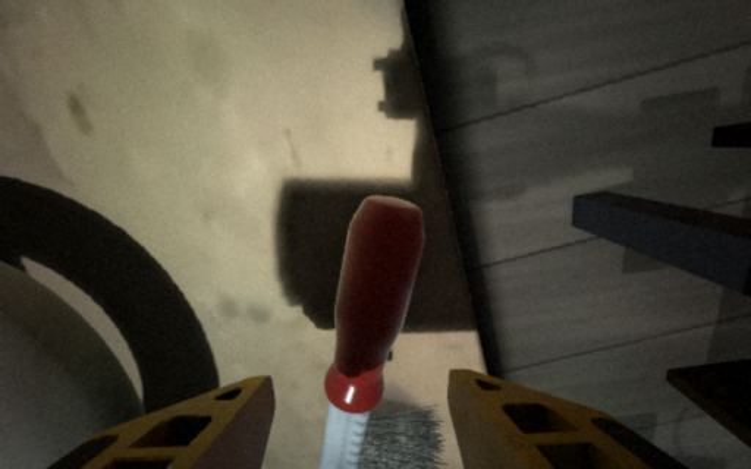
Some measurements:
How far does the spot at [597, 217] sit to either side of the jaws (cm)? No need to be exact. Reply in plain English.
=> The horizontal offset in the image from the tool tip to the spot at [597, 217] is 28cm to the right.
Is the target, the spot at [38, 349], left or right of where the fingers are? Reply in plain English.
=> To center on the spot at [38, 349], the arm must translate left.
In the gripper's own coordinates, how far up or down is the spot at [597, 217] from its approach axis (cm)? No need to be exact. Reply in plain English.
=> For the arm to point straight at the spot at [597, 217], its up/down shift in the tool frame is 2cm down.
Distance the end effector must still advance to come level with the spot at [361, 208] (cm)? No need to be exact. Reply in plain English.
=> The axial distance from the jaws to the spot at [361, 208] is 4cm.
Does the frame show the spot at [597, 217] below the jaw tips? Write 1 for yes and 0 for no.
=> 0.
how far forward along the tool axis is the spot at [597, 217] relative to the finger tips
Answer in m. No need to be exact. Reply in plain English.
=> Only counting the approach direction, the spot at [597, 217] is forward of the fingertip plane by 0.25m.
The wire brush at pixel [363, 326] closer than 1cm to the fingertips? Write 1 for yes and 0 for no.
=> 0
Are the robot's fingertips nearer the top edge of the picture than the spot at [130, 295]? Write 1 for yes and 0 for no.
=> 0.
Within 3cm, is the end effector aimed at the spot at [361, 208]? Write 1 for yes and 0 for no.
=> 0
